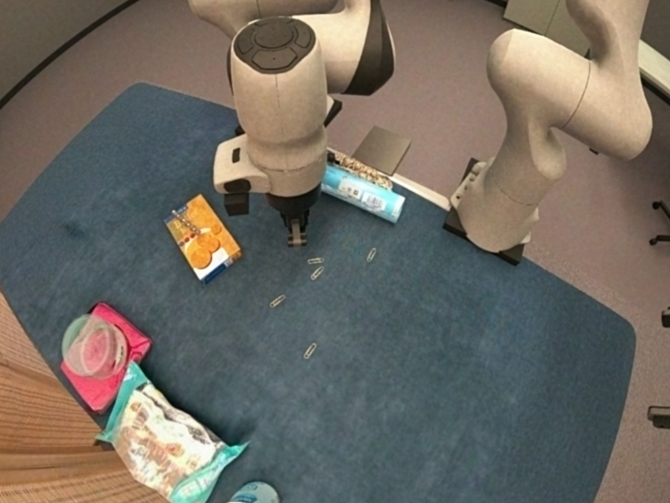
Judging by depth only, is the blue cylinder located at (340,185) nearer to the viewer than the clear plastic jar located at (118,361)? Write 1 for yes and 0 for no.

0

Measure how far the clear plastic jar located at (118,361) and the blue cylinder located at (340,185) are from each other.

50.5 cm.

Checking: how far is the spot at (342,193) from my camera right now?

65.7 cm.

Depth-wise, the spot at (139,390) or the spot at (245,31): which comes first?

The spot at (245,31).

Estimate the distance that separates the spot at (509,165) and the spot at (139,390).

68.4 cm.

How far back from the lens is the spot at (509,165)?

48.5 cm.

